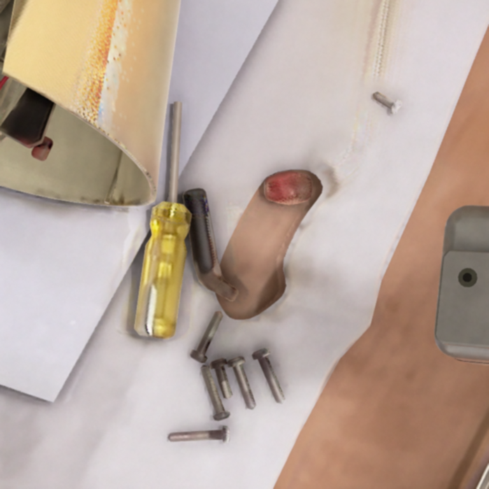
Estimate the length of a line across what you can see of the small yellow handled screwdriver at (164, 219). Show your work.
Physical span ≈ 1.5 cm
Edges: (150, 217), (190, 223)
Apparent span = sqrt((190 - 150)^2 + (223 - 217)^2) = 40 px
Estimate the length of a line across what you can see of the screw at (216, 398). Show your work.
Physical span ≈ 2.1 cm
Edges: (208, 366), (222, 419)
Apparent span = sqrt((222 - 208)^2 + (419 - 366)^2) = 55 px
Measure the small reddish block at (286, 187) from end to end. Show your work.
Physical span ≈ 1.8 cm
Edges: (264, 187), (312, 187)
Apparent span = 312 - 264 = 48 px
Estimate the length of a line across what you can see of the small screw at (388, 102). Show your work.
Physical span ≈ 1.2 cm
Edges: (372, 95), (399, 108)
Apparent span = sqrt((399 - 372)^2 + (108 - 95)^2) = 30 px
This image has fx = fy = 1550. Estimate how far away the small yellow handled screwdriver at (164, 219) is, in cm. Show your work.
Depth = focal length * physical span / apparent span = 1550 * 1.5 / 40 = 58.1 cm
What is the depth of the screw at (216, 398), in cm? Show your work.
Depth = focal length * physical span / apparent span = 1550 * 2.1 / 55 = 59.2 cm
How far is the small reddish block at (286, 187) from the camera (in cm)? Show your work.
Depth = focal length * physical span / apparent span = 1550 * 1.8 / 48 = 58.1 cm
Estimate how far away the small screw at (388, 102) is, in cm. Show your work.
Depth = focal length * physical span / apparent span = 1550 * 1.2 / 30 = 62.0 cm
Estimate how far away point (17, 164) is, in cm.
57.6
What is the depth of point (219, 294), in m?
0.585
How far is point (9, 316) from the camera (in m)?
0.575
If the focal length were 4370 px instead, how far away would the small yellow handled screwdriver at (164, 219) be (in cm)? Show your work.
Depth = focal length * physical span / apparent span = 4370 * 1.5 / 40 = 163.9 cm
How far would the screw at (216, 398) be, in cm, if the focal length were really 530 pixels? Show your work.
Depth = focal length * physical span / apparent span = 530 * 2.1 / 55 = 20.2 cm
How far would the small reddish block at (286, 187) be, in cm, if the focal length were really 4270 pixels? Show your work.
Depth = focal length * physical span / apparent span = 4270 * 1.8 / 48 = 160.1 cm
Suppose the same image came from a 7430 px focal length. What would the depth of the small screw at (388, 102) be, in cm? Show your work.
Depth = focal length * physical span / apparent span = 7430 * 1.2 / 30 = 297.2 cm
